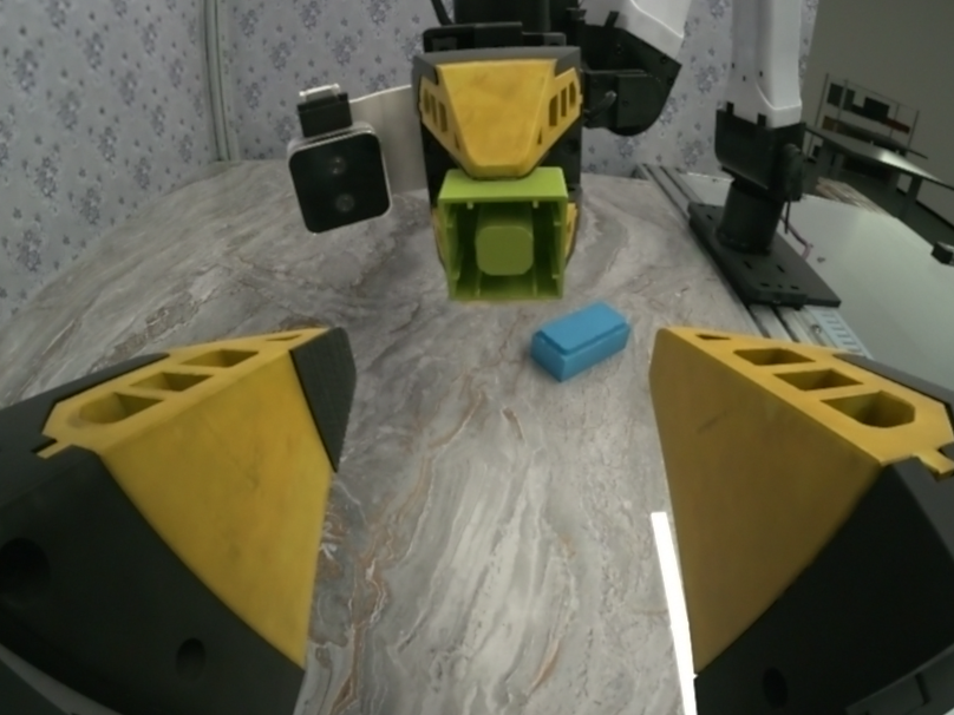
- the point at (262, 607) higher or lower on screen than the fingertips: lower
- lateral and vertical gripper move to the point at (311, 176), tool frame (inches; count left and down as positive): [3.2, -0.5]
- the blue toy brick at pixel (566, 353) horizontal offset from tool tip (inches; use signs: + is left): -1.4
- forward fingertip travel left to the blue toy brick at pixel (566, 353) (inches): 5.8
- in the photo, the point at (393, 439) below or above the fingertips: below
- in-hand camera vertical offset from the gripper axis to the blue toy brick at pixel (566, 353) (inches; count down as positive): 4.3
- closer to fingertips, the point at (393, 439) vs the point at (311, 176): point at (311, 176)
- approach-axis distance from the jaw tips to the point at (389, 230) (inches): 13.6
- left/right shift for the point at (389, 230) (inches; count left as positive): 4.8
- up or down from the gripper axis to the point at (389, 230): down
